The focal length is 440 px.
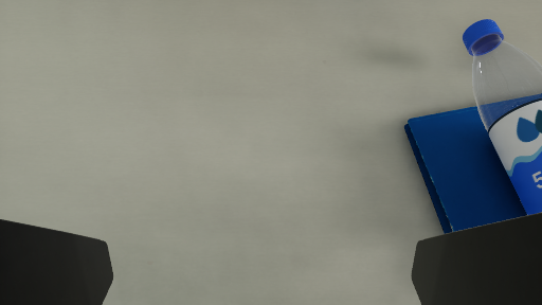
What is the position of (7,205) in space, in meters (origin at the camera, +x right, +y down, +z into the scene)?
(-0.227, 0.046, 0.383)

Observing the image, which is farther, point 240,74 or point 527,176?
point 240,74

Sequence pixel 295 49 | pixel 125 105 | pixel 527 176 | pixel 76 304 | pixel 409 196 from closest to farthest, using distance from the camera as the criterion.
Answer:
1. pixel 76 304
2. pixel 527 176
3. pixel 409 196
4. pixel 125 105
5. pixel 295 49

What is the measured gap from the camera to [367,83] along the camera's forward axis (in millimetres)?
437

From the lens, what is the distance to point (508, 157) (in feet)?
1.142

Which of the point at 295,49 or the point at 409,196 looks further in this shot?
the point at 295,49

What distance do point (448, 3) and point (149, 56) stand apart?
0.322 m

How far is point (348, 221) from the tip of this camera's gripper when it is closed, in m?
0.279

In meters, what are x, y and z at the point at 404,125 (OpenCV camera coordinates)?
(0.125, -0.025, 0.414)

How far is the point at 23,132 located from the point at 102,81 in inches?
3.37

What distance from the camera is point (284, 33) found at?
1.518 ft

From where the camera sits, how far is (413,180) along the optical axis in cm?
39.4

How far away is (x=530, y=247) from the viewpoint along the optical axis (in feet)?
0.204

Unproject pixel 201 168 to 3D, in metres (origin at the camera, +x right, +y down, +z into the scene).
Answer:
(-0.062, 0.015, 0.398)

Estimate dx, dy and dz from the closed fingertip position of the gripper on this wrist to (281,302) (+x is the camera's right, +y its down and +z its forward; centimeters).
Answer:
(1.0, 9.2, 24.1)

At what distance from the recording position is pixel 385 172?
0.397 meters

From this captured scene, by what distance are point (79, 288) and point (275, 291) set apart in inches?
10.94

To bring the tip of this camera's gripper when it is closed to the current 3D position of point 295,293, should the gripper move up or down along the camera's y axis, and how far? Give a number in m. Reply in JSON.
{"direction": "down", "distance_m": 0.086}

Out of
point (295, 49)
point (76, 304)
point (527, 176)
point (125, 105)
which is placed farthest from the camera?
point (295, 49)

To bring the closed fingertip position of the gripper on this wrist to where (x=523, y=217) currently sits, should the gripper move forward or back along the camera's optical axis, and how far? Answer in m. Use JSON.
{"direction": "back", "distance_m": 0.045}

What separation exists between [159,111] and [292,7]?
18.2cm

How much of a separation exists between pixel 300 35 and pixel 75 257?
1.326 ft

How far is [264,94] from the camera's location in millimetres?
431

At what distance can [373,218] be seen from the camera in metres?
0.379

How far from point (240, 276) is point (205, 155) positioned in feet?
0.372

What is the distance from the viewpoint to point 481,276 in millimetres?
76

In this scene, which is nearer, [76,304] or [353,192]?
[76,304]
